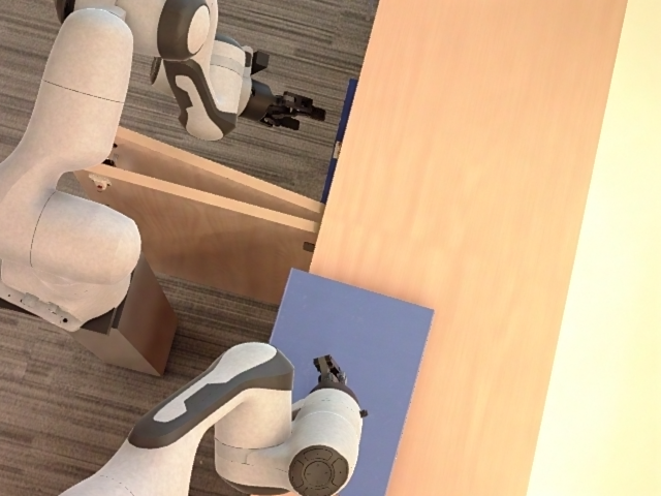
How far is the spot at (154,245) from where the picture was taken? Roughly is fine. Don't use digits. Answer: Seven feet.
The spot at (241,60) or the spot at (60,490), farther from camera? Answer: The spot at (60,490).
Need depth of the spot at (569,230) from the camera. Roughly is fine. Don't use digits. Answer: Six feet.
Would you say the spot at (639,468) lies more than 3.3 feet from where the camera is? Answer: Yes.
Give me the depth of the spot at (480,455). Roughly is fine. Don't use digits. Answer: Six feet.
Is the camera more than 3 feet away from the spot at (477,423)? Answer: Yes.
Report the point-to-point distance between the spot at (60,490) and the spot at (480,455). Roughly is fine. Don't use digits. Answer: Four feet.
